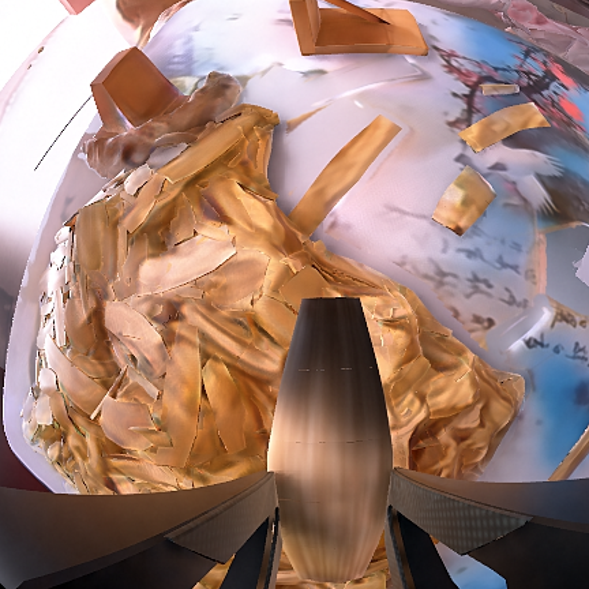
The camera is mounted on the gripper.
the 3d offset from hand to the orange-brown l-shaped block located at (306, 14) in hand frame
Use a full sentence. Answer: Seen from the gripper's frame, the fingertips reach the orange-brown l-shaped block located at (306, 14) by moving 12 millimeters to the left, 266 millimeters up and 66 millimeters forward.
